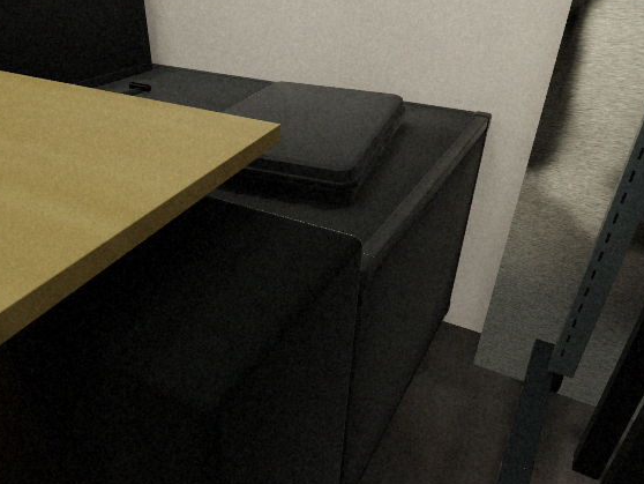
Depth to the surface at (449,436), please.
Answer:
37.1in
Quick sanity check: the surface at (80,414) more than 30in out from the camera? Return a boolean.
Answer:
False
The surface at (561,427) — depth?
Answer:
38.4in
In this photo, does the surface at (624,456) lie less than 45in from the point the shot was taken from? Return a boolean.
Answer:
True
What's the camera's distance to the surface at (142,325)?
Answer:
14.5in
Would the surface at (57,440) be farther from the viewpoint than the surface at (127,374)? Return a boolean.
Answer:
True
